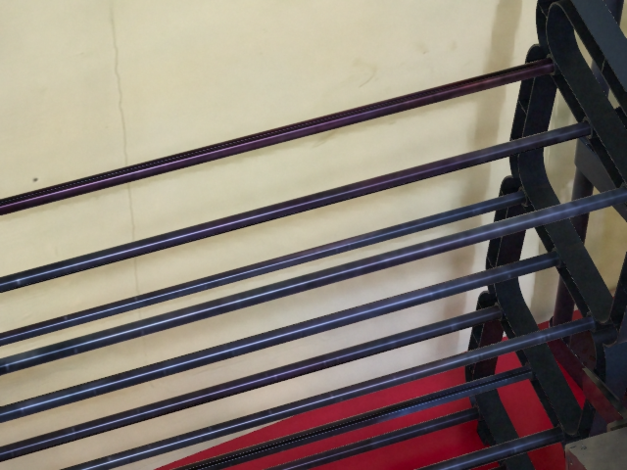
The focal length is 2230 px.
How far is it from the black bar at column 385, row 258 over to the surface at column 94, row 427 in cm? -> about 38 cm
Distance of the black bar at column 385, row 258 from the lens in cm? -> about 153 cm
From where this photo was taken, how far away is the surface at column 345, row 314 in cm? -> about 169 cm
